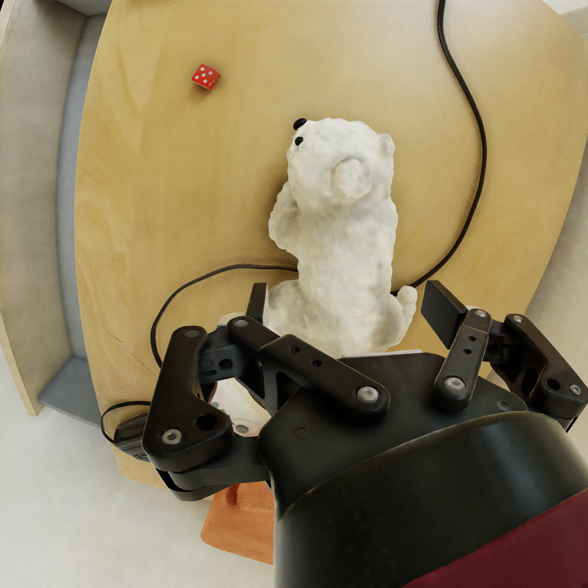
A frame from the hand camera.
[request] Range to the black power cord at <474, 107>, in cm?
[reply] 18.3 centimetres
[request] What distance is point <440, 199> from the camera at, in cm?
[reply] 22.3 centimetres
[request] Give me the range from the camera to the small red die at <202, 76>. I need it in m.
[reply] 0.168 metres
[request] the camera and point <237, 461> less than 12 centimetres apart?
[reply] yes
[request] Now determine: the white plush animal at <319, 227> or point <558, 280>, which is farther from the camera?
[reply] point <558, 280>
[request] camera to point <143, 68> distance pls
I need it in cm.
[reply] 17.1 centimetres
